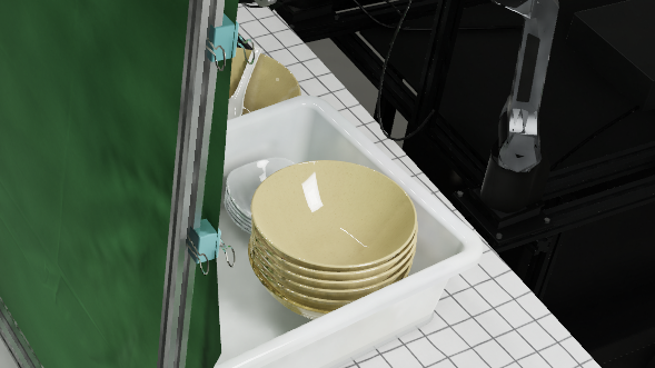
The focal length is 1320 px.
the surface at (9, 201) depth value: 1.61 m.
estimated 3D distance, the surface at (616, 201) to the surface at (542, 107): 0.28 m.
additional distance the surface at (608, 239) beyond the surface at (206, 224): 1.38 m.
nearer of the surface at (291, 351) and the surface at (88, 48): The surface at (88, 48).
distance camera to the surface at (616, 201): 2.13 m.
measured distance the surface at (88, 48) to the surface at (291, 351): 0.49 m.
distance camera to the surface at (542, 107): 2.34 m.
the surface at (608, 239) to the surface at (206, 224) straight line: 1.52 m.
